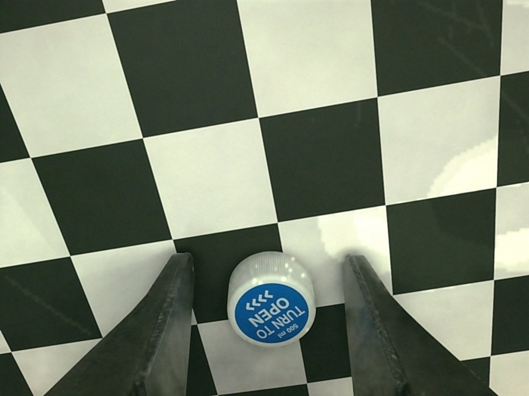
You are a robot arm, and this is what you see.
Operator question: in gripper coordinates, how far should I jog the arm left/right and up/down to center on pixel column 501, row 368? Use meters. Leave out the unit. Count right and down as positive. (0.093, 0.043)
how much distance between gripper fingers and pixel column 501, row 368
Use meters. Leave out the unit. 0.103
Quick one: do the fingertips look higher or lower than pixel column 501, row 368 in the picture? higher
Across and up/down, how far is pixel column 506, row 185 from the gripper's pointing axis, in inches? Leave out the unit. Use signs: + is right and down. (3.1, -1.5)
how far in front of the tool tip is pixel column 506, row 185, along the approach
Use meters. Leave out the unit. 0.005
